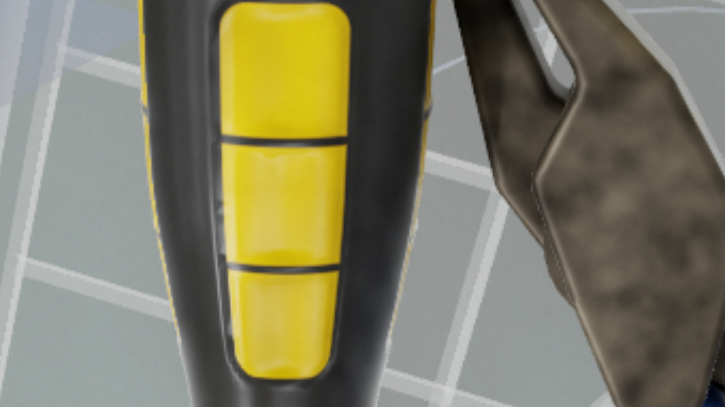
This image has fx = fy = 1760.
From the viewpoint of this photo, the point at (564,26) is 15.5 centimetres away.
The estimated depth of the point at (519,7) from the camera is 16.1 centimetres.
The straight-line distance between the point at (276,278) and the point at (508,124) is 2.6 centimetres.
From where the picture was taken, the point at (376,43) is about 14.8 centimetres away.
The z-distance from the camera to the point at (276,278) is 15.4 centimetres.
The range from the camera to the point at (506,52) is 15.9 centimetres.
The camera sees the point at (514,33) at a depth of 15.9 centimetres.
